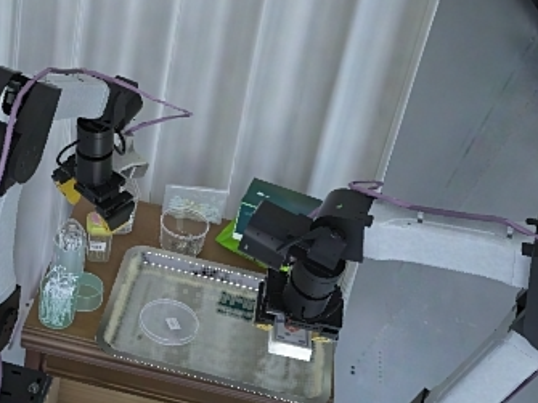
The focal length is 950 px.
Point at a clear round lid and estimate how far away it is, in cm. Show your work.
Location: (171, 317)
Endpoints: (140, 321), (198, 321)
Apparent size = 198 − 140 = 58 px
Real size ≈ 9.3 cm
Distance from the camera = focal length × real size ÷ apparent size = 950 × 9.3 ÷ 58 = 152.3 cm
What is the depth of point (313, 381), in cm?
142.3
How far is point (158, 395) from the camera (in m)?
1.485
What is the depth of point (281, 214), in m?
1.178
